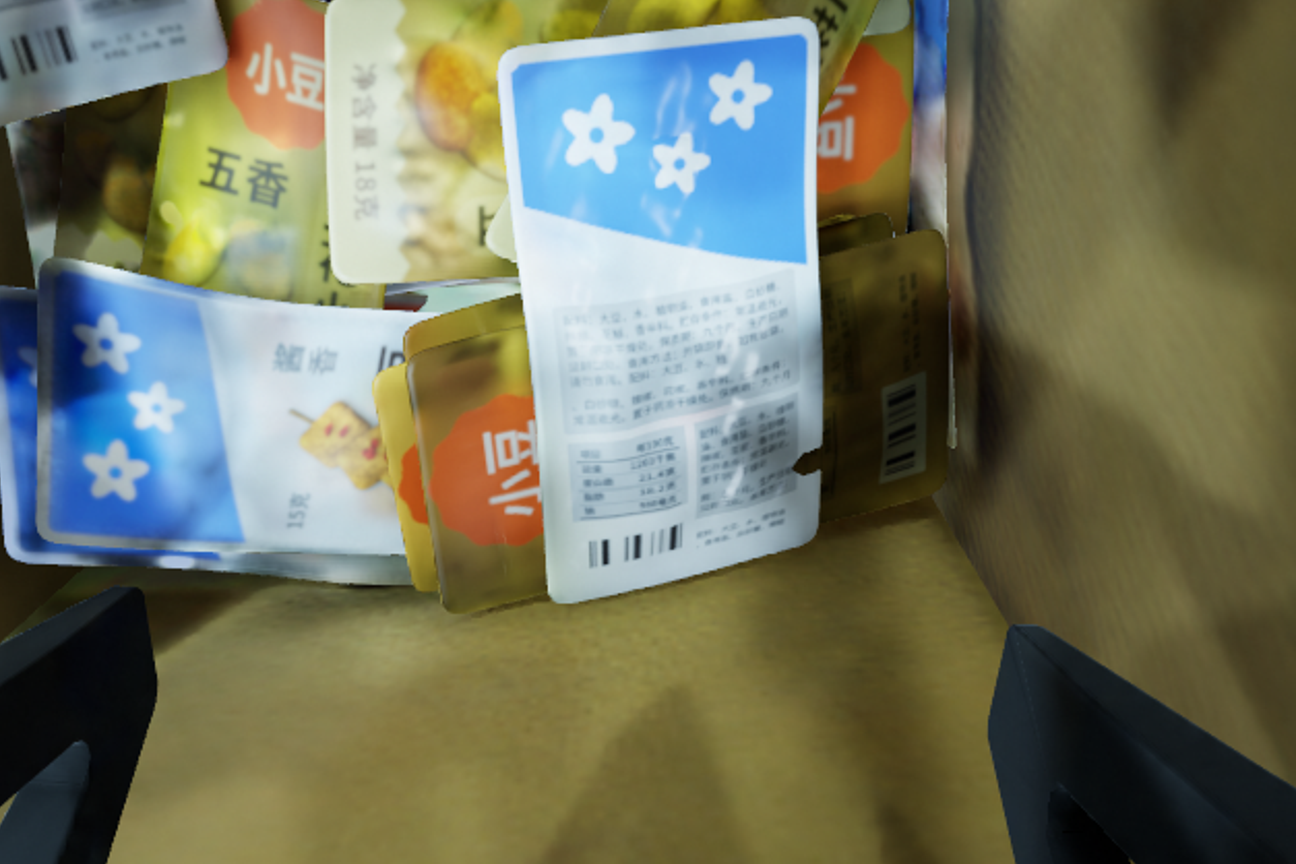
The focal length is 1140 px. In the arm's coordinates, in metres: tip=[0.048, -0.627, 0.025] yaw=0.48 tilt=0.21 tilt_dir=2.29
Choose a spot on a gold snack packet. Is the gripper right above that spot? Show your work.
Gold snack packet: at (891, 435)
Going straight down, the gripper lands at: (618, 338)
Error right in the picture ≈ 0.063 m
Error up in the picture ≈ -0.028 m
Picture right, in the arm's axes = (cos(yaw), sin(yaw)) = (cos(0.48), sin(0.48)) = (0.887, 0.462)
Picture up, in the arm's axes = (-sin(yaw), cos(yaw)) = (-0.462, 0.887)
Move = error right · picture right + error up · picture up = 0.063 · (0.887, 0.462) + (-0.028) · (-0.462, 0.887) = (0.069, 0.004) m
Goal = tip + move = (0.048, -0.627) + (0.069, 0.004) = (0.117, -0.623) m
Distance to move = √(0.069² + 0.004²) = 0.069 m
Lined up (within 0.02 m)? 0.069 ≥ 0.02, so no
